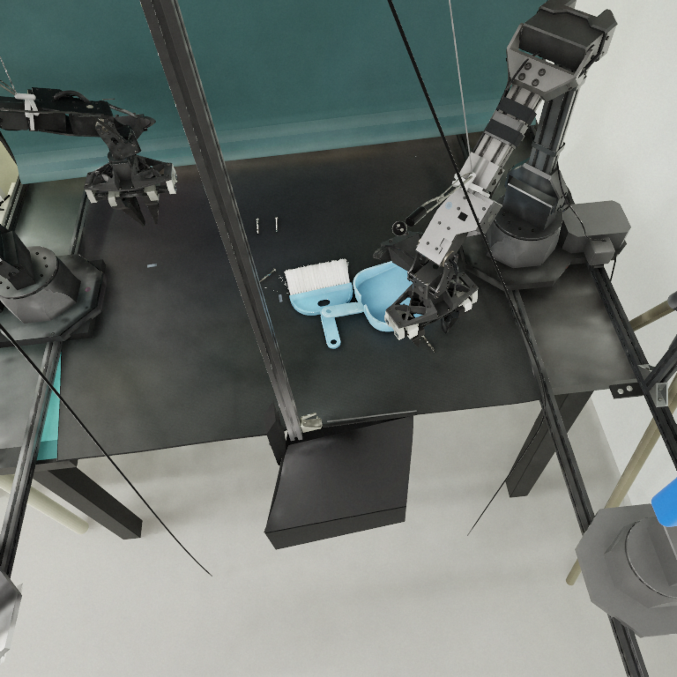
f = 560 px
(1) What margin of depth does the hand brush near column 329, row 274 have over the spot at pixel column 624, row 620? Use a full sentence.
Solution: From the viewpoint, the hand brush near column 329, row 274 is farther than the spot at pixel column 624, row 620 by approximately 15.1 inches.
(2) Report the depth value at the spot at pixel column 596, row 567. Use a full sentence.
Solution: The distance between the lens and the spot at pixel column 596, row 567 is 30.1 inches.
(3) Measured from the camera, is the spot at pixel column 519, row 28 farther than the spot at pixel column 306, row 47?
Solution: No
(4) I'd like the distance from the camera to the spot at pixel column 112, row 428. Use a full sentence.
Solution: The range from the camera to the spot at pixel column 112, row 428 is 37.9 inches.
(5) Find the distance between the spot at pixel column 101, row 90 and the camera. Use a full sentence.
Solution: Along the camera's viewing axis, the spot at pixel column 101, row 90 is 46.8 inches out.
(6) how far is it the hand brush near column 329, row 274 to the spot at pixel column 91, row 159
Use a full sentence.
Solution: As the crow flies, the hand brush near column 329, row 274 to the spot at pixel column 91, row 159 is 25.4 inches.
